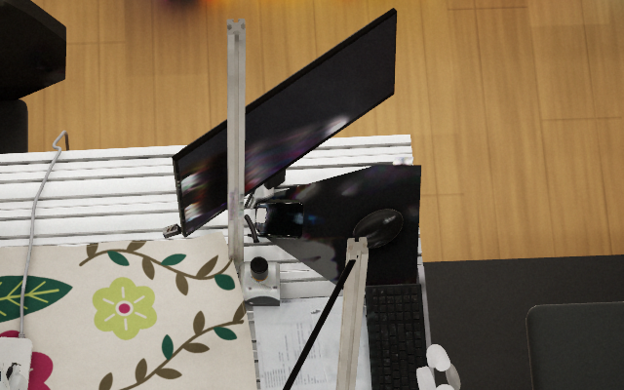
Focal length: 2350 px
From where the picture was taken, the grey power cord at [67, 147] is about 4.72 m away.
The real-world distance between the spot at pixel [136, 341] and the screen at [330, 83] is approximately 0.61 m.
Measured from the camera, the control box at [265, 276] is 4.38 m away.
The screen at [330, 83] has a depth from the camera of 4.26 m.
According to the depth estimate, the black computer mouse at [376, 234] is 4.47 m from the camera.
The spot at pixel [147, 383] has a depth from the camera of 4.36 m.
